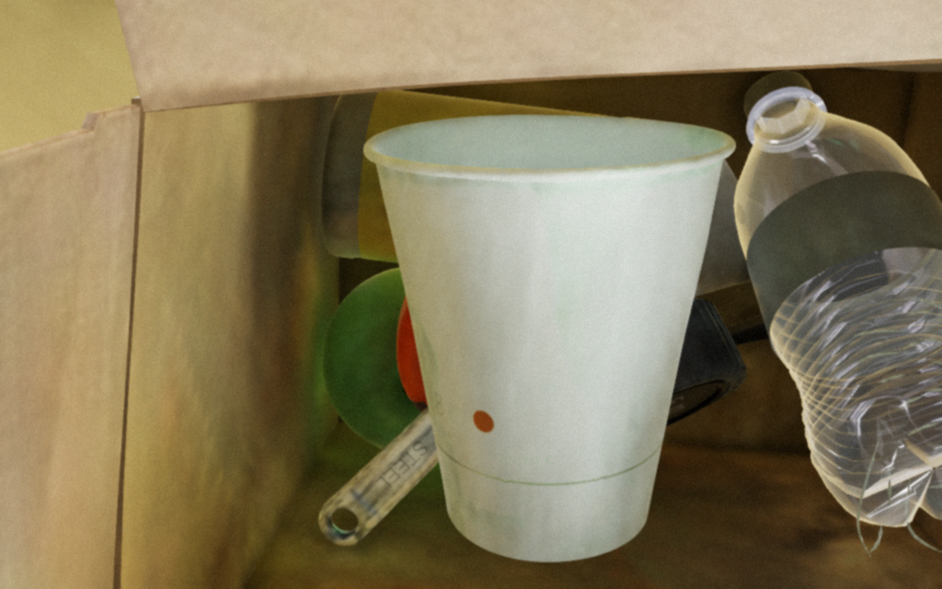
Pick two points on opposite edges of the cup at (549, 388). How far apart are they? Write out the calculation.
Real size ≈ 12.7 cm
Edge pixels: (549, 115), (549, 562)
Apparent size = 562 - 115 = 447 px
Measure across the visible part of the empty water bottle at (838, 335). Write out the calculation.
Real size ≈ 12.7 cm
Edge pixels: (838, 115), (838, 500)
Apparent size = 500 - 115 = 385 px
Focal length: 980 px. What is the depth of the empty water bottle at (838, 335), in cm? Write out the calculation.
Distance = focal length × real size / apparent size = 980 × 12.7 / 385 = 32.3 cm
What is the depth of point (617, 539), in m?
0.265
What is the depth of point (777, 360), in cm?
42.0
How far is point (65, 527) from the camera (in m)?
0.186
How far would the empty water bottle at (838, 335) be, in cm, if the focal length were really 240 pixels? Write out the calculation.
Distance = focal length × real size / apparent size = 240 × 12.7 / 385 = 7.9 cm
